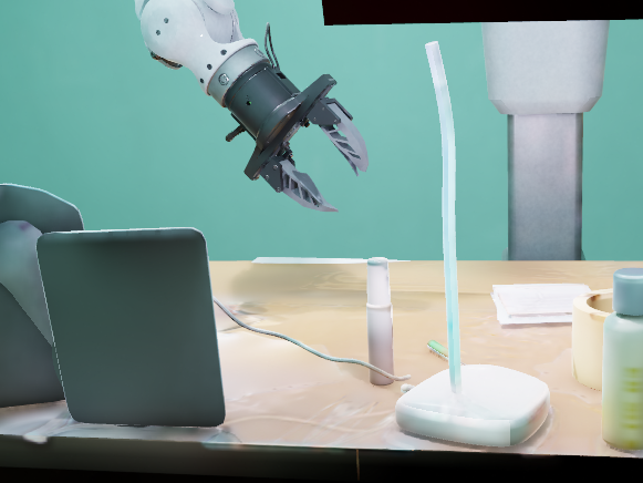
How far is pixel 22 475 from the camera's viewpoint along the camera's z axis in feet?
2.649

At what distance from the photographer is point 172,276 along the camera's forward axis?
70.7 cm

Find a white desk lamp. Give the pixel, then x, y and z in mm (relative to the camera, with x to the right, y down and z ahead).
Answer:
(483, 415), at (116, 125, 688)

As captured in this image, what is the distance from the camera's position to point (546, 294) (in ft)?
3.381

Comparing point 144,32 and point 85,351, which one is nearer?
point 85,351

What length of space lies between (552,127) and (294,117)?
395 millimetres

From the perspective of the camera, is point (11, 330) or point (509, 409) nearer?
point (509, 409)

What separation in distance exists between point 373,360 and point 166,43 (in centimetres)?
44.9

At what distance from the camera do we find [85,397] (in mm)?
761

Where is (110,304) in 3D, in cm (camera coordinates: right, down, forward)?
(-15.7, 4.7, 72.6)

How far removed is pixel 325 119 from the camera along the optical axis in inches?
40.86

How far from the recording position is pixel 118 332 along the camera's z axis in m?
0.734

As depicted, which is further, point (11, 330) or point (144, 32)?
point (144, 32)

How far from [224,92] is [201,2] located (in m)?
0.101

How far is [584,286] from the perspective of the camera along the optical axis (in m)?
1.062

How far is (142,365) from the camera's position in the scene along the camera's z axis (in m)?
0.740

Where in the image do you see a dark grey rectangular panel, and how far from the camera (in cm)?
(112, 342), 73.8 cm

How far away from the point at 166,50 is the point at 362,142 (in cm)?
23.5

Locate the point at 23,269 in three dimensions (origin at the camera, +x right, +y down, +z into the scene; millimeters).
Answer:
(-225, 22, 744)

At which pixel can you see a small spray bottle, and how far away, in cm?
(377, 337), 80.8 cm
